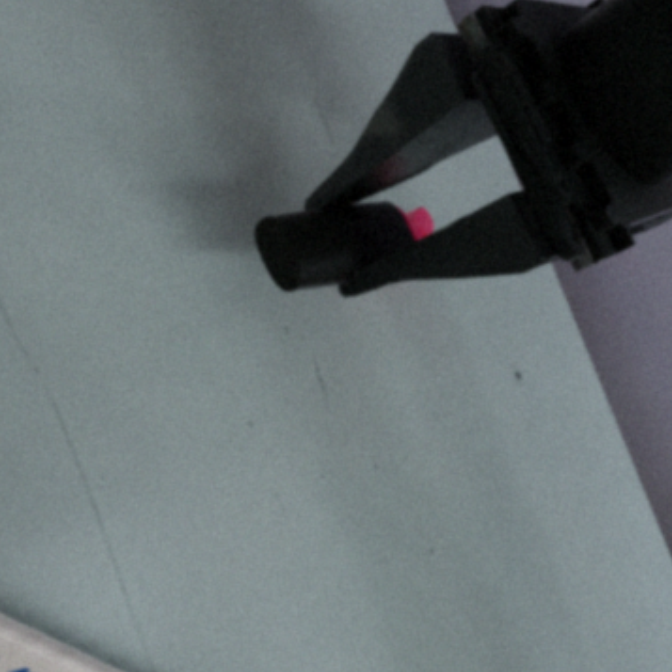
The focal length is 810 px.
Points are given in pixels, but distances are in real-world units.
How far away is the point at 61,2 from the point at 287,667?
229 mm

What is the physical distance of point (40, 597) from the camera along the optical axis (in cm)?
20.5

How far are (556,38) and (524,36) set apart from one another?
17mm

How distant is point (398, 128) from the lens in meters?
0.243

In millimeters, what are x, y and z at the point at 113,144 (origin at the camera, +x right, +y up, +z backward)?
(-74, 65, -271)

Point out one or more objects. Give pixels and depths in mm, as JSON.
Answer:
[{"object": "black highlighter", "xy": [296, 245], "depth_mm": 246}, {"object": "white pen", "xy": [19, 654], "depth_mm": 186}]

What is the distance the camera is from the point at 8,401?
214 mm

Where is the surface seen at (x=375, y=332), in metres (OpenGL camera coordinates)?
(0.018, 0.003, -0.359)

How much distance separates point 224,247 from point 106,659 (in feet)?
0.466

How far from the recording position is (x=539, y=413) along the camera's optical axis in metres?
0.467

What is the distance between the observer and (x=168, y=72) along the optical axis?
30.6 cm

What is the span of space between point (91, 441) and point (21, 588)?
4.1cm

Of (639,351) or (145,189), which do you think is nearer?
(145,189)

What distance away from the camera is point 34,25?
26.1cm

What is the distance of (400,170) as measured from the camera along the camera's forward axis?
271mm

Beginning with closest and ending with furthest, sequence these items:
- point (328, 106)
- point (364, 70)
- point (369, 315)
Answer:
point (369, 315)
point (328, 106)
point (364, 70)

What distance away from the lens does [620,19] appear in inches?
8.46

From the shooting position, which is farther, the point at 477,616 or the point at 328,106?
the point at 328,106
